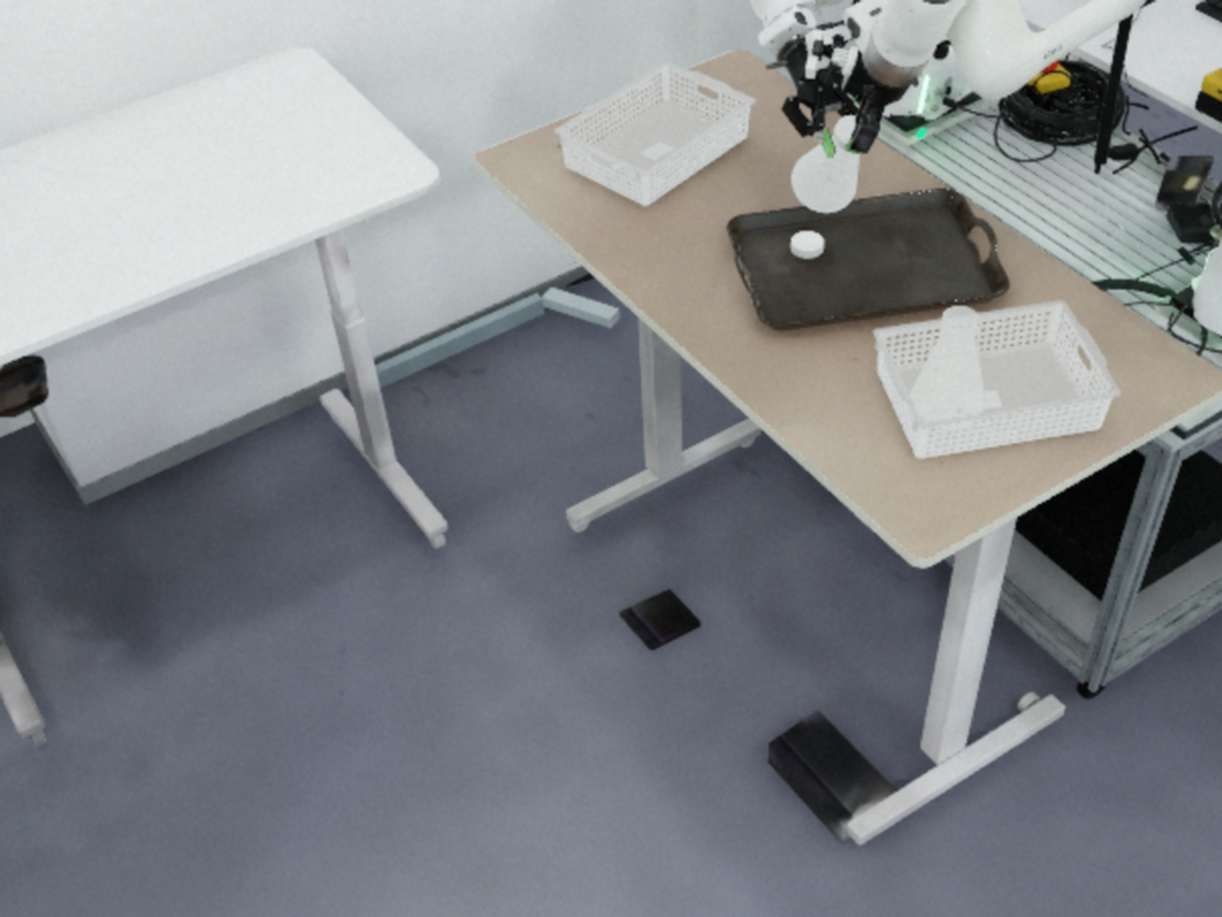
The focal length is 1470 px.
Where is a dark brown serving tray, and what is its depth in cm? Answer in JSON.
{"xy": [864, 270], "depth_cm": 232.1}
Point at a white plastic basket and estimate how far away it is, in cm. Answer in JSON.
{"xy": [674, 142], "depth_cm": 259.0}
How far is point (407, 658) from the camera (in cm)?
301.2
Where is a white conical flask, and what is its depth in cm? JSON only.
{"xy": [838, 183], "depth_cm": 227.7}
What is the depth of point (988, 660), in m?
2.938
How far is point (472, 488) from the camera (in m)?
3.326
